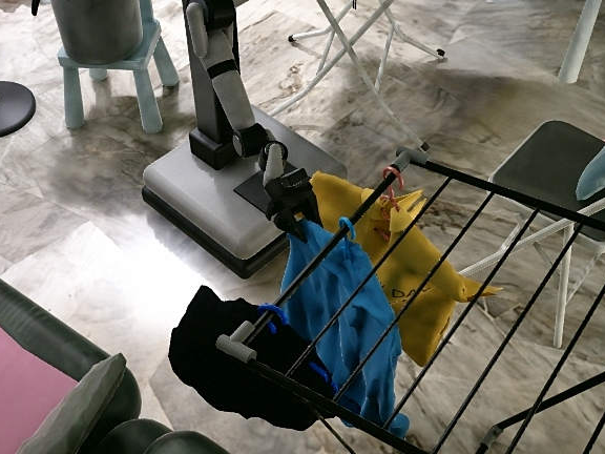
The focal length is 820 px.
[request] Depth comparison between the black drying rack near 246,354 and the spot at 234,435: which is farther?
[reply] spot at 234,435
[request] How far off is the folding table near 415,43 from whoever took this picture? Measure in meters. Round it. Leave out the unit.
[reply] 3.1
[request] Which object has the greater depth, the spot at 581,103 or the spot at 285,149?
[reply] spot at 581,103
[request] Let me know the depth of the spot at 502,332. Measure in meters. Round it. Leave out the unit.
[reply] 2.4
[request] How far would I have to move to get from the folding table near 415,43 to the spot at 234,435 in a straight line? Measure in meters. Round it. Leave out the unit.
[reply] 1.7
